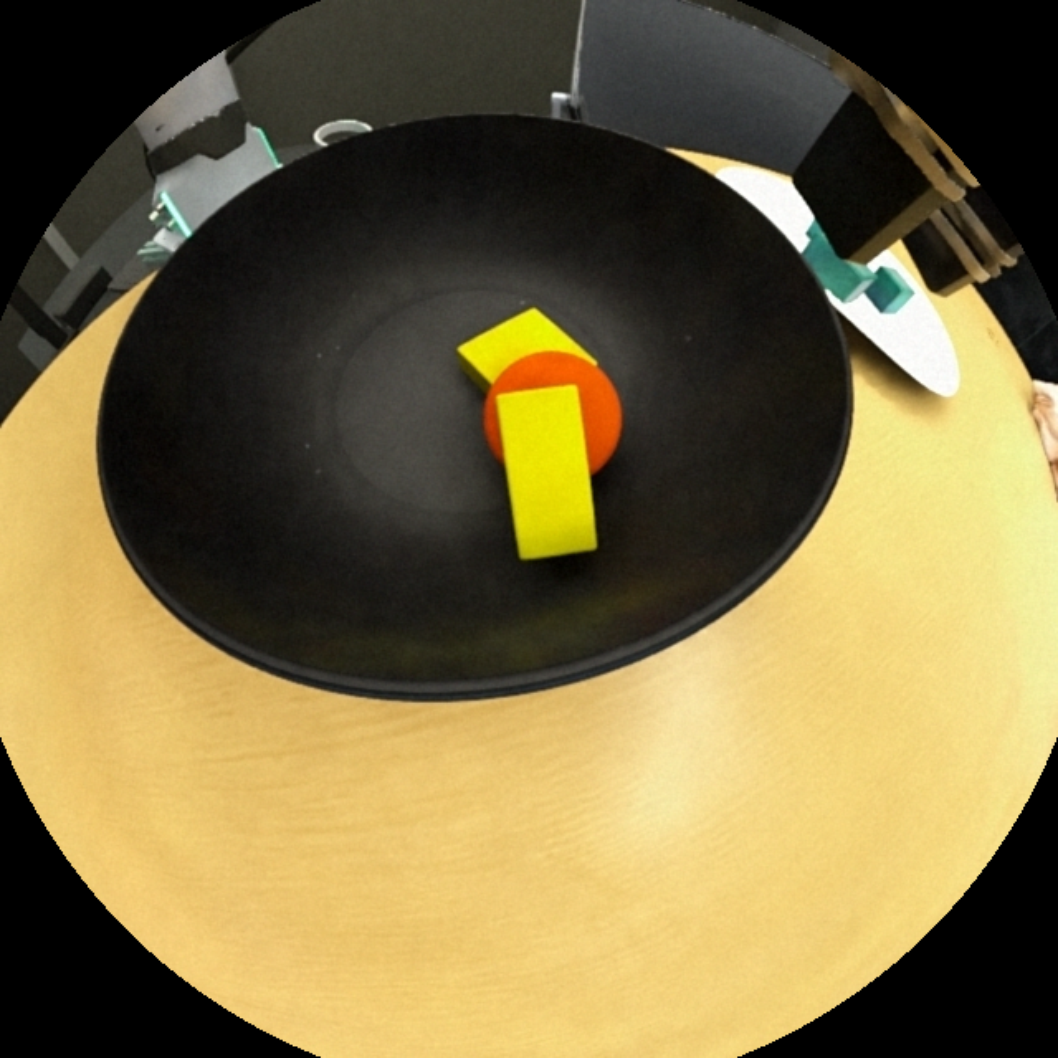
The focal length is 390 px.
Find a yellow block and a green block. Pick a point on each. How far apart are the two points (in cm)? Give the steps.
Yellow block: pixel (538, 480), depth ~ 7.2 cm
Green block: pixel (886, 288), depth ~ 14.7 cm
Difference in the image plane ~ 28.4 cm
Depth difference = 14.7 - 7.2 = 7.5 cm
Straight-line distance = sqrt(difference in the image plane**2 + depth difference**2) = sqrt(28.4**2 + 7.5**2) = 29.4 cm
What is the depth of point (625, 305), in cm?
12.3
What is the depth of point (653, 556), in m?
0.08
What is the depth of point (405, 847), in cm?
8.2
